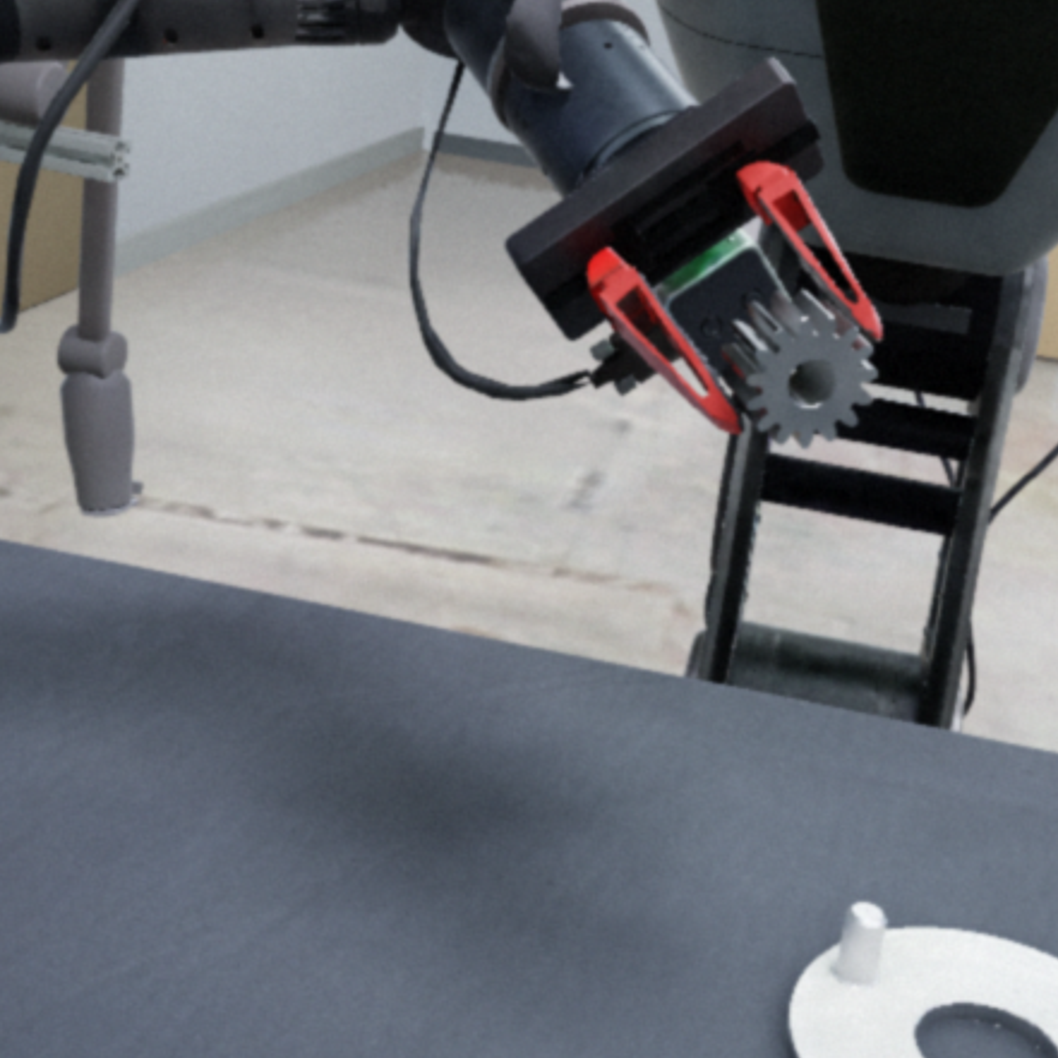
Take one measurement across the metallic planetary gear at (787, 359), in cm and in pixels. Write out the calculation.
Real size ~ 4.4 cm
Endpoints: (751, 323), (853, 425)
Apparent size = sqrt((853 - 751)**2 + (425 - 323)**2) = 144 px
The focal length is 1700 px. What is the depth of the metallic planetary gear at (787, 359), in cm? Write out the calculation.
Distance from the camera = focal length * real size / apparent size = 1700 * 4.4 / 144 = 51.9 cm
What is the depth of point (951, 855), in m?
0.712
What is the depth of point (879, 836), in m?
0.719
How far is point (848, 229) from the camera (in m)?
1.001
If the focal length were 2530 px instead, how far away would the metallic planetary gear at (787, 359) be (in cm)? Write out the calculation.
Distance from the camera = focal length * real size / apparent size = 2530 * 4.4 / 144 = 77.3 cm
